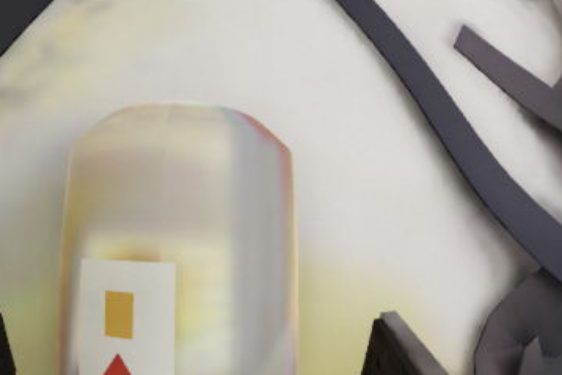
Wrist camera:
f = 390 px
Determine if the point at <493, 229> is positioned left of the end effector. No.
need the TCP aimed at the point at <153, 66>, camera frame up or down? Up.
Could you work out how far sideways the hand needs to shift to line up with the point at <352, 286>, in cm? Right by 5.6 centimetres.
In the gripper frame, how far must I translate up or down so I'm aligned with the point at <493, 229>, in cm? Up by 0.8 centimetres.
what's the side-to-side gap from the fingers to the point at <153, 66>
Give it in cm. Left by 1.8 centimetres.
